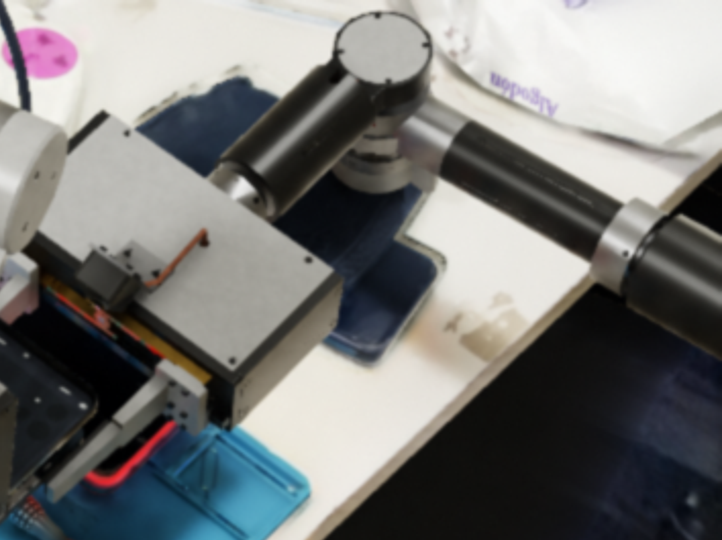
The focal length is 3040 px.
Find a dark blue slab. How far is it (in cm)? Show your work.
Pixel: (362, 325)
Edges: (352, 284), (407, 321)
Size in pixels = √((407 − 352)² + (321 − 284)²) = 66 px
Physical size ≈ 3.5 cm
Depth = focal length × physical size / size in pixels = 3040 × 3.5 / 66 = 161.2 cm
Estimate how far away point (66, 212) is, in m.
1.48
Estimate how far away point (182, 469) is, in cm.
153.9
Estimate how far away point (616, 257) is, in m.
1.51
